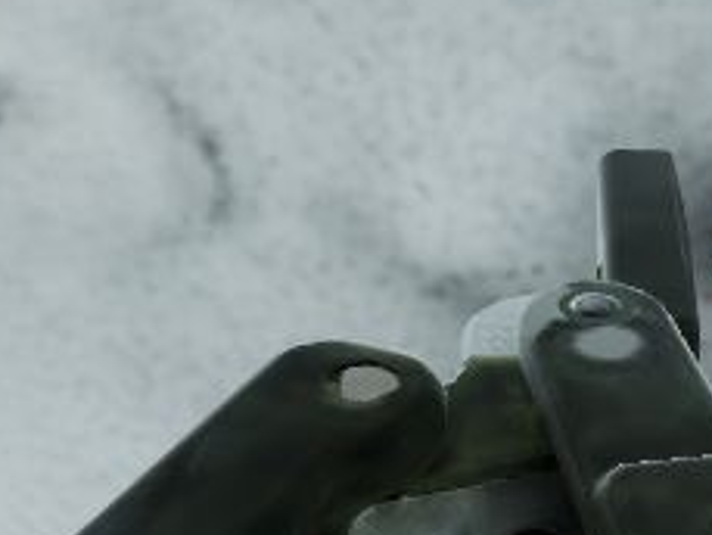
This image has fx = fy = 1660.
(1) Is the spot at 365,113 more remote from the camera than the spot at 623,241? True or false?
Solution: true
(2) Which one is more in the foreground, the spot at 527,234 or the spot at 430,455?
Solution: Pretty sure it's the spot at 430,455.
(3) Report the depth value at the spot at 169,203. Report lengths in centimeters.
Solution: About 18.0 cm.
